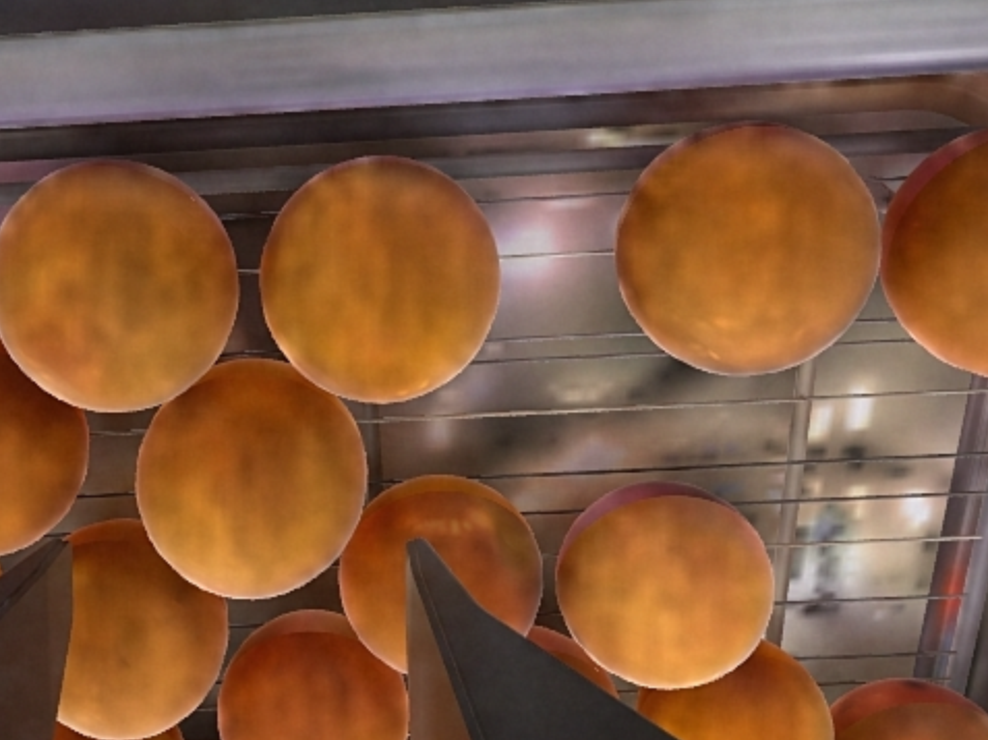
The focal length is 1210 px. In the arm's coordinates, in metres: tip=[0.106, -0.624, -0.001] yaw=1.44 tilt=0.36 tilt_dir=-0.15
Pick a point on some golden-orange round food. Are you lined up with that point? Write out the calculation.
Golden-orange round food: pixel (291, 490)
Where the gripper would land: (249, 501)
Error right in the image ≈ 0.006 m
Error up in the image ≈ 0.001 m
Image right, in the arm's axes = (cos(yaw), sin(yaw)) = (cos(1.44), sin(1.44)) = (0.130, 0.991)
Image up, in the arm's axes = (-sin(yaw), cos(yaw)) = (-0.991, 0.130)
Move = error right · image right + error up · image up = 0.006 · (0.130, 0.991) + 0.001 · (-0.991, 0.130) = (0.000, 0.006) m
Target = tip + move = (0.106, -0.624) + (0.000, 0.006) = (0.106, -0.618) m
Length of the move = √(0.000² + 0.006²) = 0.006 m
Lined up (within 0.02 m)? 0.006 < 0.02, so yes
